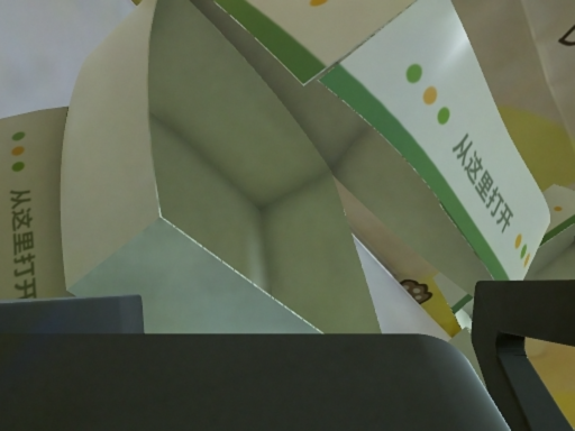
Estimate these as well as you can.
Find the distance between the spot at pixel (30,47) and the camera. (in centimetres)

31.7

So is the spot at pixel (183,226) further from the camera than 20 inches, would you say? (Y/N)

N

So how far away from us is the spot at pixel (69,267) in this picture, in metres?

0.144

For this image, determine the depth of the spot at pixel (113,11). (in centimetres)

43.0

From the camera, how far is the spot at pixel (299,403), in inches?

1.6

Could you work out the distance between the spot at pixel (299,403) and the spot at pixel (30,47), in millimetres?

326

